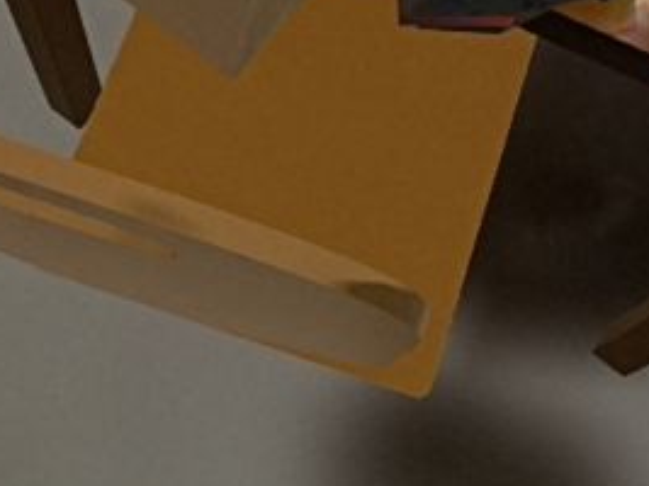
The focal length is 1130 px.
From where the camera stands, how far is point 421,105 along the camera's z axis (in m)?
0.964

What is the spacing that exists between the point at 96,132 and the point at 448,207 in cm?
29.9

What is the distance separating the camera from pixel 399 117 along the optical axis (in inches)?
37.77

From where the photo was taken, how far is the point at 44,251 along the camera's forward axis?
2.163ft

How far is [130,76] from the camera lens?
952mm

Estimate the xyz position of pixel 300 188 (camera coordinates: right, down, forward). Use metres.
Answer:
(-0.020, -0.046, 0.936)

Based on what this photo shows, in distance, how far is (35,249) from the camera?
2.178 ft

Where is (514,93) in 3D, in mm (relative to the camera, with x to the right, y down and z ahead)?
(165, -130, 975)

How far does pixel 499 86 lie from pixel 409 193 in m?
0.129

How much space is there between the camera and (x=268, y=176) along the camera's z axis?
0.937 metres

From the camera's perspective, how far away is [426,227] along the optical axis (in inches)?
36.79

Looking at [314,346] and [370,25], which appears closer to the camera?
[314,346]

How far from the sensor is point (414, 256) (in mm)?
927

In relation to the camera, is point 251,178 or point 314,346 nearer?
point 314,346

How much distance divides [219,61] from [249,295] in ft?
0.407

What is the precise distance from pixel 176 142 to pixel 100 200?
499mm
